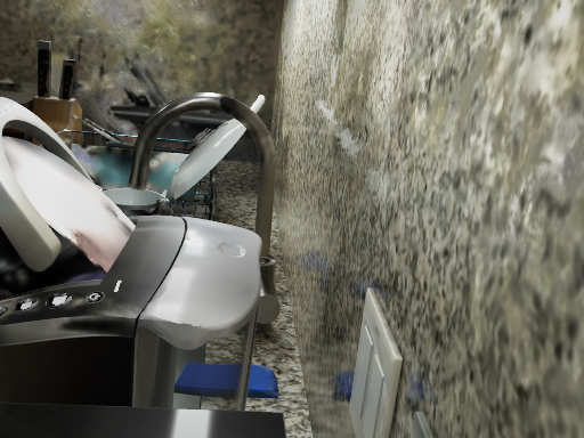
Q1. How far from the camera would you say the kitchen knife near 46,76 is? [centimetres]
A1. 174.7 centimeters

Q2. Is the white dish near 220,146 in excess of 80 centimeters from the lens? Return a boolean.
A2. true

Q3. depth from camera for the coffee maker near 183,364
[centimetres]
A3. 40.2 centimeters

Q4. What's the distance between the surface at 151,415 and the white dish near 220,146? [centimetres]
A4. 105.2 centimeters

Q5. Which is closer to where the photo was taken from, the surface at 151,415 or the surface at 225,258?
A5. the surface at 151,415

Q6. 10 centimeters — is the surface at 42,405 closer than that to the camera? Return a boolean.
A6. false

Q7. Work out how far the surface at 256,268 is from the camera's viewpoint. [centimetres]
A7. 46.6 centimeters

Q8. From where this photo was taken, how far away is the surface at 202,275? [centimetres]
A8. 44.0 centimeters

